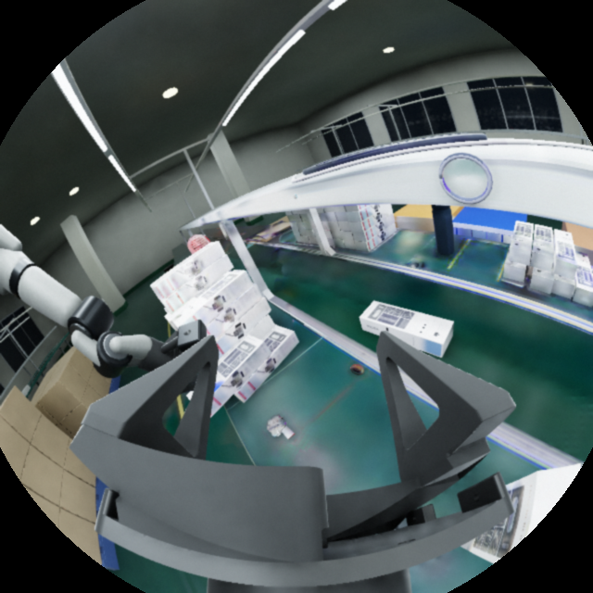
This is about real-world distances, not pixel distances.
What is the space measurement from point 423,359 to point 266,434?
0.402 meters

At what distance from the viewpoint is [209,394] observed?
0.335ft

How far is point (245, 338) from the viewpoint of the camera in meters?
0.526

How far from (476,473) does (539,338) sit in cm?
30.4

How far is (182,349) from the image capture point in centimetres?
29.6

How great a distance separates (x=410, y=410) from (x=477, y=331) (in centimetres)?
42.9

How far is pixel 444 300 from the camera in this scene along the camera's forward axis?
485 mm

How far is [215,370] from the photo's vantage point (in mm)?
113

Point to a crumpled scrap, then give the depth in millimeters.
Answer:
(278,422), 385 millimeters

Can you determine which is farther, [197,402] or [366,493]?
[197,402]

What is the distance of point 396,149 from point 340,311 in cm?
43.5

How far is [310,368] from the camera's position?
486mm

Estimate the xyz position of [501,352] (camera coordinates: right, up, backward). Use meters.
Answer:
(0.394, -0.108, -0.306)

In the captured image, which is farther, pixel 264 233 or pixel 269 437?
pixel 264 233

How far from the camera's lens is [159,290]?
47.7 centimetres

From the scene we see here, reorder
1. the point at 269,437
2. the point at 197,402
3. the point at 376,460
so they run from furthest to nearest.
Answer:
the point at 269,437
the point at 376,460
the point at 197,402

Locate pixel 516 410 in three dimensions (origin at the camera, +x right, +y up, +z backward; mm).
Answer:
(354, -184, -212)

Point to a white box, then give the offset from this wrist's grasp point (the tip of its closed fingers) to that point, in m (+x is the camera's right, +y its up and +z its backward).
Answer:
(512, 269), offset (0.550, 0.094, -0.276)

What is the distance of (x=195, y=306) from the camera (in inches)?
18.83
